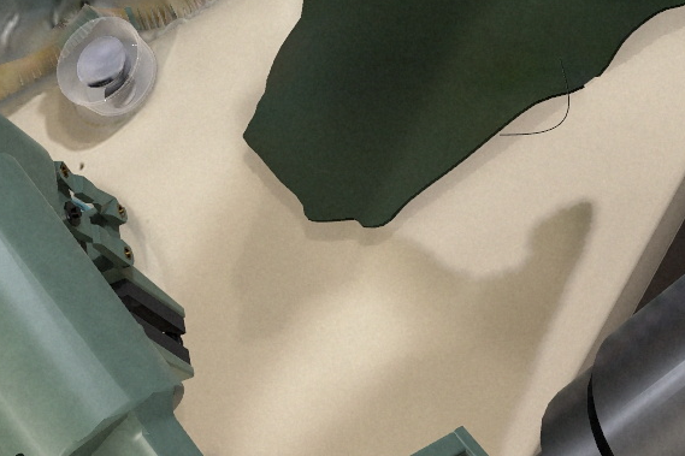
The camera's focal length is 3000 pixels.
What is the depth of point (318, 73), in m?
1.310
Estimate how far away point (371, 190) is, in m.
1.270
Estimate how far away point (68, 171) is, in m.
1.186
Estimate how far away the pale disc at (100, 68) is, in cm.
136.4
